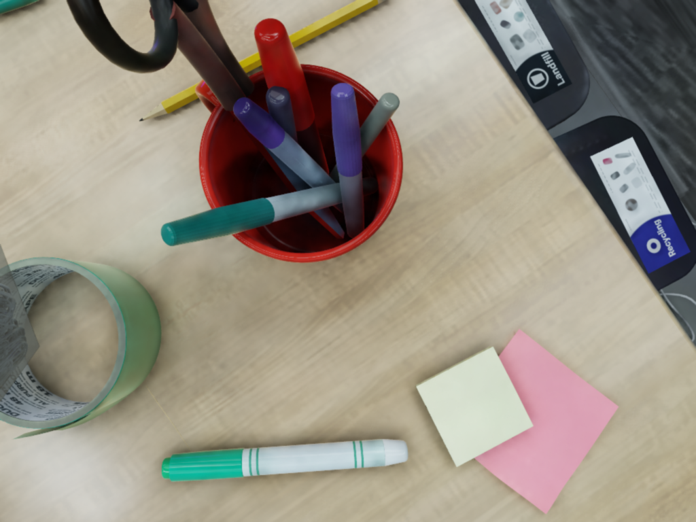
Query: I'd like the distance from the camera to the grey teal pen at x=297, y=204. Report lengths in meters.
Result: 0.223 metres
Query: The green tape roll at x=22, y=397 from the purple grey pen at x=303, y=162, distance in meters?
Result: 0.195 metres
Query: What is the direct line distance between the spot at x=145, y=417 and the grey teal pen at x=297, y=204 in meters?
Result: 0.162 metres
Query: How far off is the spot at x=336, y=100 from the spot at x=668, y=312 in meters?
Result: 0.246 metres
